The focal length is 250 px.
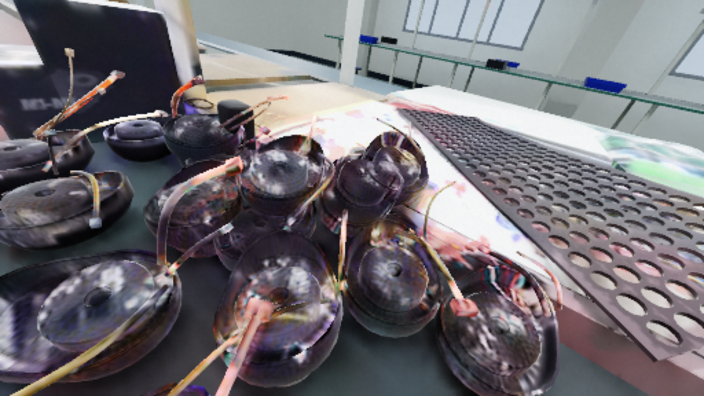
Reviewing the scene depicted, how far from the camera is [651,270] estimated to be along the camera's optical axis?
0.679 ft

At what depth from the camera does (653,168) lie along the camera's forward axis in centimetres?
42.6

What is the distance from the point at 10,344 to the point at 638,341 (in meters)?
0.33

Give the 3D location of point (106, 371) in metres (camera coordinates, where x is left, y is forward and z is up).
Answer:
(0.119, 0.123, -0.085)

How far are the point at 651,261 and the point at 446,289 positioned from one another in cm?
14.8

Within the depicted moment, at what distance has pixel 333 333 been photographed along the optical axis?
0.413 feet

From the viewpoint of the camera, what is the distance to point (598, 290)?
0.17 metres

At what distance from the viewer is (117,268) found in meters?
0.14

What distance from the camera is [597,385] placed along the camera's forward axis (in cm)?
16.9

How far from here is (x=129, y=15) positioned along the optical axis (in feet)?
0.98

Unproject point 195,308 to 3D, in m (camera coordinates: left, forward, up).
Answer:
(0.107, 0.173, -0.076)

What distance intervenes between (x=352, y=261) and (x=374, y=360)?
0.209ft

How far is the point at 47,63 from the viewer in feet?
0.90

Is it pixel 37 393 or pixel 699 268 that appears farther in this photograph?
pixel 699 268

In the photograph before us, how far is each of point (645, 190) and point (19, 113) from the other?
68.4 cm

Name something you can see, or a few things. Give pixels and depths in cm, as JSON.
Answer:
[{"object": "motors", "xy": [293, 283], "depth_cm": 14.1}]

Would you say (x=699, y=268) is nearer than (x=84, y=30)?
Yes

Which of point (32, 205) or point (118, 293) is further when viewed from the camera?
point (32, 205)
